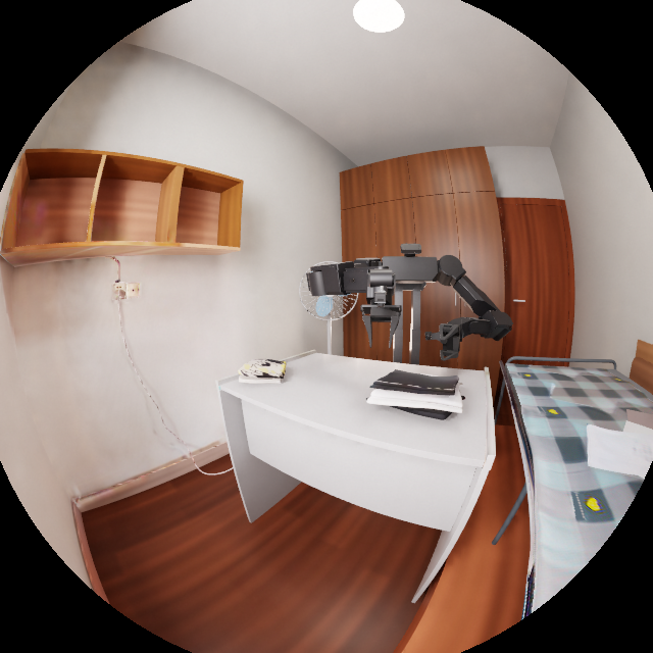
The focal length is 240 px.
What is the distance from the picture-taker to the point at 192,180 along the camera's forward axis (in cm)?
100.4

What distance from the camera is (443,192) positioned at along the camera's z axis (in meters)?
1.748

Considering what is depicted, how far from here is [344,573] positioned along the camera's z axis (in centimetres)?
58.4

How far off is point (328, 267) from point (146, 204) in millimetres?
1037

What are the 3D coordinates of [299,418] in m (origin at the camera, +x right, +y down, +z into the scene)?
(-0.066, 0.224, 0.559)

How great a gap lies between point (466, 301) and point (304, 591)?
138.8 cm

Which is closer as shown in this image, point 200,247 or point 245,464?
point 245,464

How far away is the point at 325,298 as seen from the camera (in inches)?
66.54

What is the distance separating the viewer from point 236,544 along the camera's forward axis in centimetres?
70.1

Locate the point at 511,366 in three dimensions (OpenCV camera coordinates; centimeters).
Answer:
(102.6, 22.3, 106.2)

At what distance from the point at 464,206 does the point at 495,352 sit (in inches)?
49.50

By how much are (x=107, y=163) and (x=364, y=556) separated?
79.00 inches

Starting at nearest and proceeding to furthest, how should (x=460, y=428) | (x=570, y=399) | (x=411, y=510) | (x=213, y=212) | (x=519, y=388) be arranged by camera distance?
(x=460, y=428)
(x=411, y=510)
(x=570, y=399)
(x=519, y=388)
(x=213, y=212)

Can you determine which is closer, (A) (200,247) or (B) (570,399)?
(B) (570,399)

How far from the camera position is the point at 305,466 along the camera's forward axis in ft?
2.277

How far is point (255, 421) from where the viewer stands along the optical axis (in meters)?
0.809

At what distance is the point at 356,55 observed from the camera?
0.920 meters
